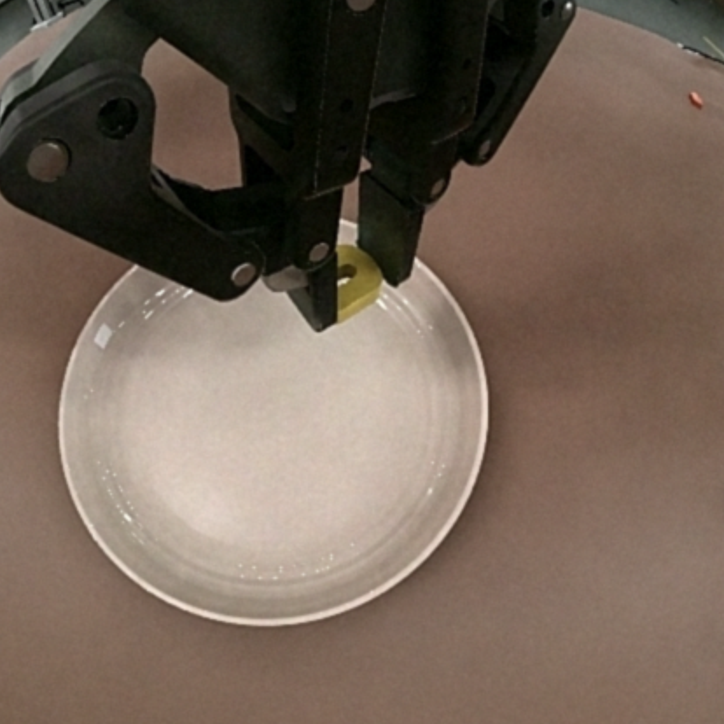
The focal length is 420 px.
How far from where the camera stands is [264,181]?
0.299 feet

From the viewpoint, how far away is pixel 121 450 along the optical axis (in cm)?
18.0

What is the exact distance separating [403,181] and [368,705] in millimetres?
209

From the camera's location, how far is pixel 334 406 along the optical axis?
19.4 centimetres

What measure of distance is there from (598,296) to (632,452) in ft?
0.318

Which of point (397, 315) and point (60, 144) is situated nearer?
point (60, 144)

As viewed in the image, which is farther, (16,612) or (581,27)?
(581,27)

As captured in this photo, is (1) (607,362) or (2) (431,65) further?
(1) (607,362)

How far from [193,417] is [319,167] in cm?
15.7

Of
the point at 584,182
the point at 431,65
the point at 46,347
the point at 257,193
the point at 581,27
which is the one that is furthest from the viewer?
the point at 581,27

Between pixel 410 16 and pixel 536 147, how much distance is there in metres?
0.287

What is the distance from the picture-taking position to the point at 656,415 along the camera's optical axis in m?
0.201

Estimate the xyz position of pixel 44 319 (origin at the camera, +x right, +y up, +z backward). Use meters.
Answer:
(-0.202, 0.020, -0.212)

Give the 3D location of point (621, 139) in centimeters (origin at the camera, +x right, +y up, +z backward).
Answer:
(25.1, 19.6, -30.0)

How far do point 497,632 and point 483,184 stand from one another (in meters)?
0.268

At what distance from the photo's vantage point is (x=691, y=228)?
0.851 feet

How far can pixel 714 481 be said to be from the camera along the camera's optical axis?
0.184 metres

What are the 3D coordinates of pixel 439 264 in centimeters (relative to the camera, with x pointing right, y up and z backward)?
(4.6, 5.5, -23.5)

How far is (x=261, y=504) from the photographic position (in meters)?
0.176

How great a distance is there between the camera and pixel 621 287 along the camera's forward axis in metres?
0.233

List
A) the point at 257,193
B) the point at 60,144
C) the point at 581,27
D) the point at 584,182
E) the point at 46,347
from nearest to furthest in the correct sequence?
the point at 60,144
the point at 257,193
the point at 46,347
the point at 584,182
the point at 581,27

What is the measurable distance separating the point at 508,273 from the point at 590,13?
0.659 m

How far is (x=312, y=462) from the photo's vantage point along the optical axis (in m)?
0.183
